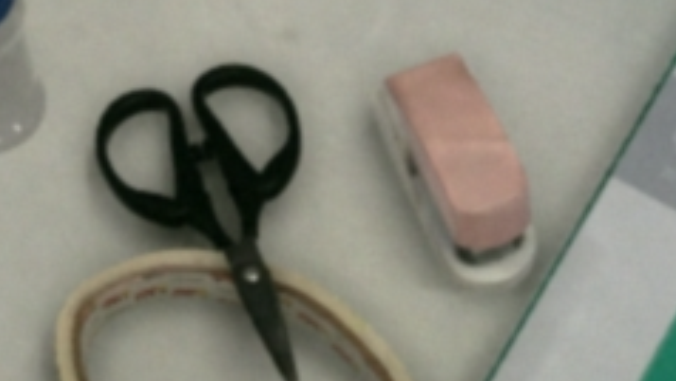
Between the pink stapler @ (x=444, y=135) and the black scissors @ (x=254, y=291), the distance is 6.9 centimetres.
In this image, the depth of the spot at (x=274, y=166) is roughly 81.3 centimetres.
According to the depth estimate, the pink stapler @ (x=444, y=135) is 79.8 centimetres from the camera.
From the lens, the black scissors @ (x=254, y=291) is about 78.7 centimetres away.
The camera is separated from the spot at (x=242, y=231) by 80.1 centimetres.
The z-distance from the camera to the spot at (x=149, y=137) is 83.8 centimetres.
